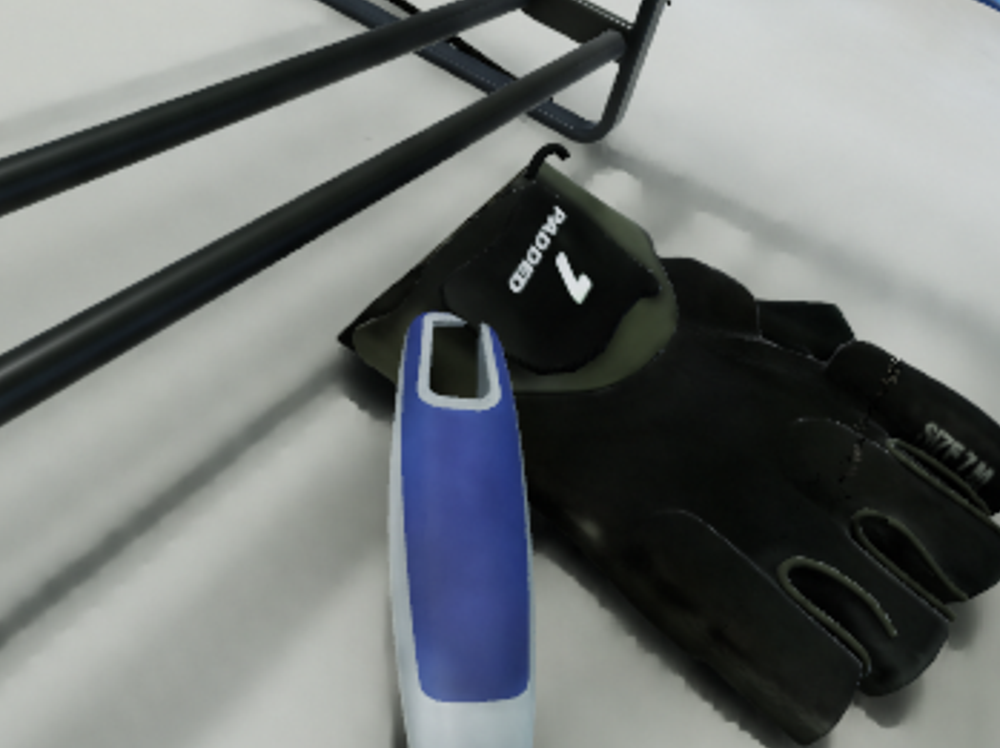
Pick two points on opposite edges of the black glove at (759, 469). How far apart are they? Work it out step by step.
True size ≈ 14.7 cm
Edges: (464, 223), (947, 626)
Size in the image = √((947 − 464)² + (626 − 223)²) = 629 px
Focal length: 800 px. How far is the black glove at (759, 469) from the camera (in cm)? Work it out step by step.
Distance from the camera = focal length × true size ÷ size in the image = 800 × 14.7 ÷ 629 = 18.7 cm
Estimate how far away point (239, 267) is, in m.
0.155
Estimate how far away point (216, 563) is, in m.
0.162
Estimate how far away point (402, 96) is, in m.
0.305
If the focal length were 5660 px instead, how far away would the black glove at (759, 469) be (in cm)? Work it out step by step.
Distance from the camera = focal length × true size ÷ size in the image = 5660 × 14.7 ÷ 629 = 132.3 cm
